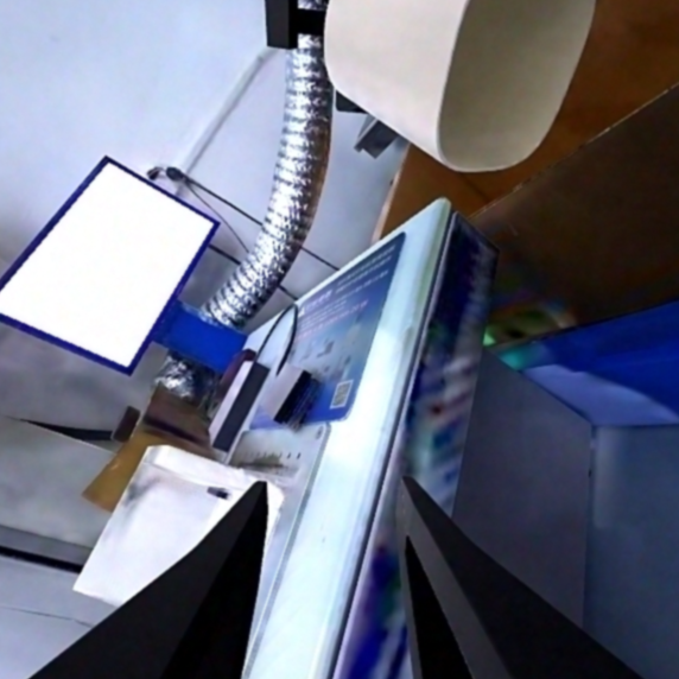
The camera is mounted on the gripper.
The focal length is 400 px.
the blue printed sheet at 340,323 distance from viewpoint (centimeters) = 52.0
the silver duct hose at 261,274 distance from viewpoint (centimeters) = 98.0
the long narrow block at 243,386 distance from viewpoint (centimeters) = 67.5
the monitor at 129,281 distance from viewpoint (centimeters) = 87.4
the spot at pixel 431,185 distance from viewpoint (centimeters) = 95.4
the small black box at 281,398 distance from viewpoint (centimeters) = 46.4
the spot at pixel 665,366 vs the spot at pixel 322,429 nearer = spot at pixel 322,429
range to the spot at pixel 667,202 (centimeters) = 43.3
